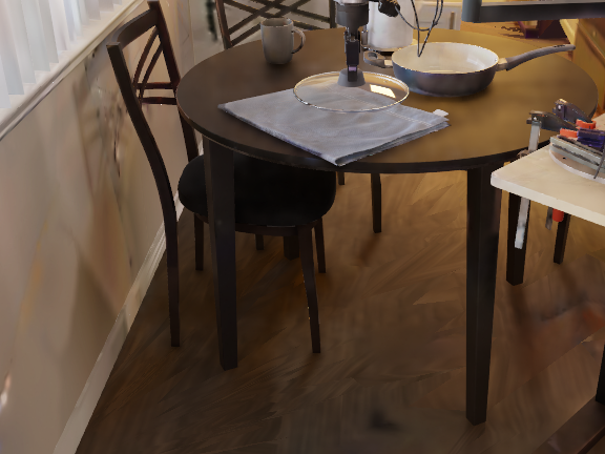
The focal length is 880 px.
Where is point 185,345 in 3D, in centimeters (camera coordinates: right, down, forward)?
(-33.3, 33.7, 251.3)

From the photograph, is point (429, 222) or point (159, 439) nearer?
point (159, 439)

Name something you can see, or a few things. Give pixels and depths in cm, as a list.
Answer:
- folded towel (395, 127): 193.0 cm
- gray pan (432, 77): 206.7 cm
- chair (223, 21): 304.2 cm
- clear pan lid (341, 93): 197.0 cm
- gray mug (273, 38): 234.0 cm

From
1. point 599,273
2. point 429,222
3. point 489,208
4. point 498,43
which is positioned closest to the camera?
point 489,208

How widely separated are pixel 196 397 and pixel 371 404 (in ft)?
1.494

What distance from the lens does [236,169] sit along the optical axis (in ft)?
8.118

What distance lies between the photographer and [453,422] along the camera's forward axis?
218.1 cm

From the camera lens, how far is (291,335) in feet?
8.324

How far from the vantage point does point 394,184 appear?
3421 millimetres

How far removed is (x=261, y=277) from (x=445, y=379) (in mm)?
756

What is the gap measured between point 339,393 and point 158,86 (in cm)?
100.8

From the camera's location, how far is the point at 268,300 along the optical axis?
8.891 ft

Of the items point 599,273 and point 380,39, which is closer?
point 380,39

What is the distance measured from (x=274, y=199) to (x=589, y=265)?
45.55 inches

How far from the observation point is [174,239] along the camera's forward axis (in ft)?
7.732

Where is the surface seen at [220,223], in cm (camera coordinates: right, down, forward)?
(-20.5, -0.9, 219.1)

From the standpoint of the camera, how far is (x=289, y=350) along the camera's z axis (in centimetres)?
247.4

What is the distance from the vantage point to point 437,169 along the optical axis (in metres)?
1.791
